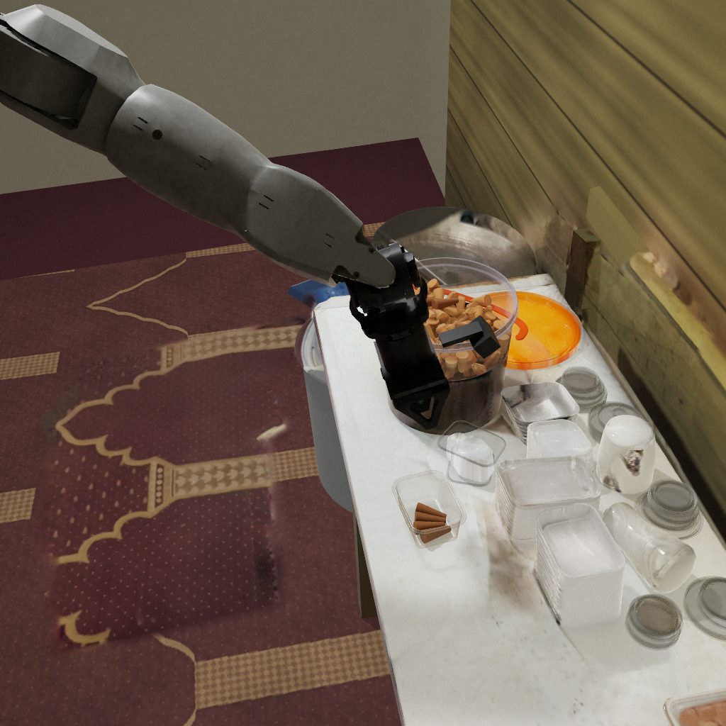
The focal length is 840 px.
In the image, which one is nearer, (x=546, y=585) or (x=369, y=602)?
(x=546, y=585)

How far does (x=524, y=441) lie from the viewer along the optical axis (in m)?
1.191

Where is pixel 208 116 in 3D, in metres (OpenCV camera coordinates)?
(-0.162, -0.258, 0.879)

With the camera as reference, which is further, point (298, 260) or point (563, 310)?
point (563, 310)

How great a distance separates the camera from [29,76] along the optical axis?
859mm

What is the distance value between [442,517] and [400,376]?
0.759ft

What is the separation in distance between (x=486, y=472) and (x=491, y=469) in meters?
0.016

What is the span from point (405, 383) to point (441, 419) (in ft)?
0.847

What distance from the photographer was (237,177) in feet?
2.810

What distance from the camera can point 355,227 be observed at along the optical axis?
33.46 inches

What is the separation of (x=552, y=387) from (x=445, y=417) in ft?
0.575

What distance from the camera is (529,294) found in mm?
1479

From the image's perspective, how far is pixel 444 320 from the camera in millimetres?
1189

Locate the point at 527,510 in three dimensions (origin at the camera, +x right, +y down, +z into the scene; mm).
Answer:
(198, 179, 1015)

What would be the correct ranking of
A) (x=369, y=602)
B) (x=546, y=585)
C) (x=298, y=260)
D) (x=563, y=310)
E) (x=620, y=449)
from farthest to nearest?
(x=369, y=602)
(x=563, y=310)
(x=620, y=449)
(x=546, y=585)
(x=298, y=260)

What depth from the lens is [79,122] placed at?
2.936 ft

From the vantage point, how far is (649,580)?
3.178 ft
